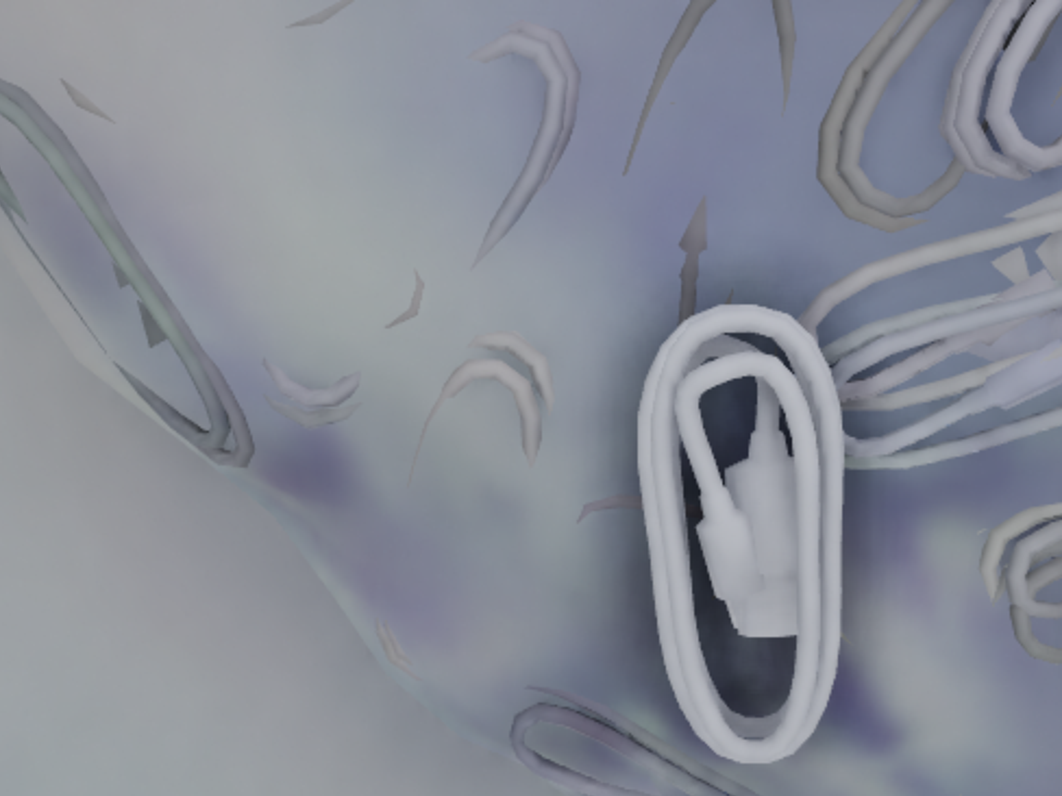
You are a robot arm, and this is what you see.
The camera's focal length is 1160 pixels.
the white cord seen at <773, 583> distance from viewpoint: 6.8 inches
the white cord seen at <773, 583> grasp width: 1.1 inches
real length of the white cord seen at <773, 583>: 2.8 inches
